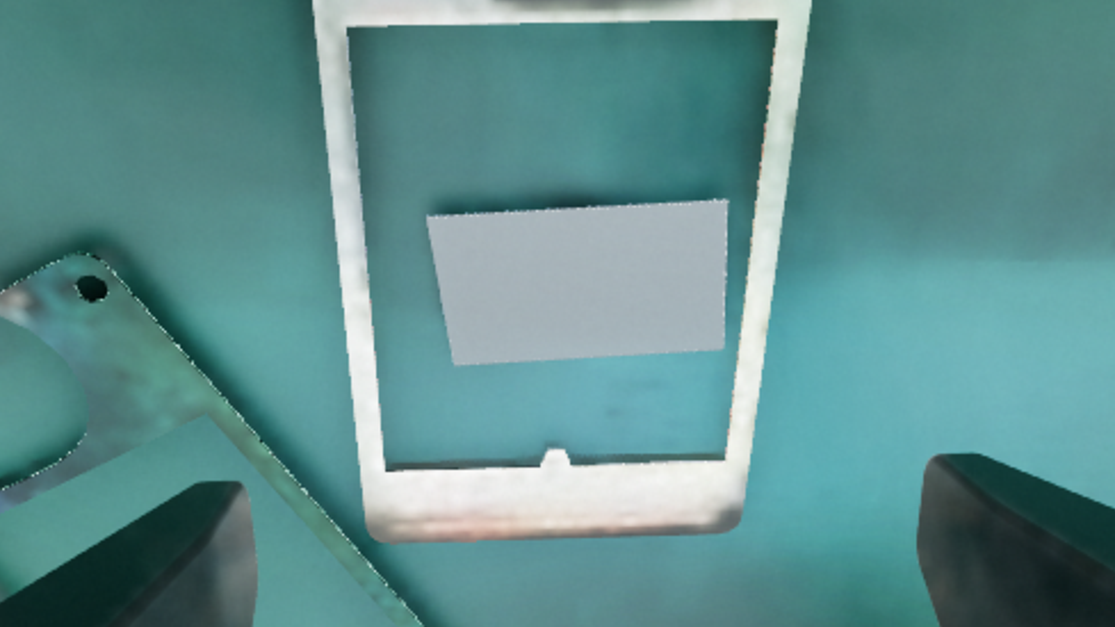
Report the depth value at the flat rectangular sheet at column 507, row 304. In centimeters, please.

Roughly 15 centimeters from the viewpoint.

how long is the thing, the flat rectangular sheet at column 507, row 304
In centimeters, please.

around 3 centimeters

